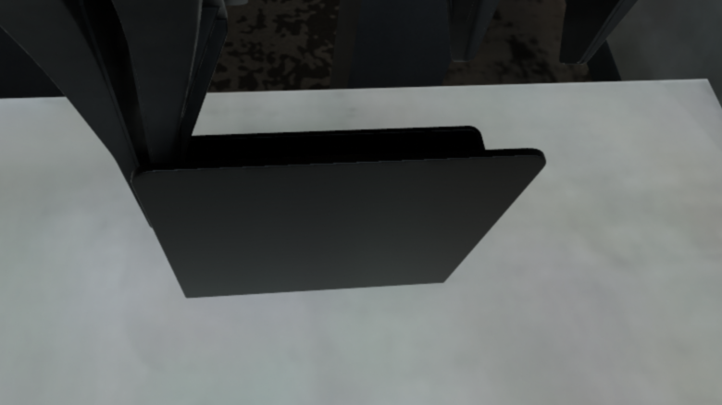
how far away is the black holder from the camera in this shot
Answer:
approx. 19.2 centimeters
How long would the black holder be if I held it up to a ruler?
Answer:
approx. 12.4 centimeters
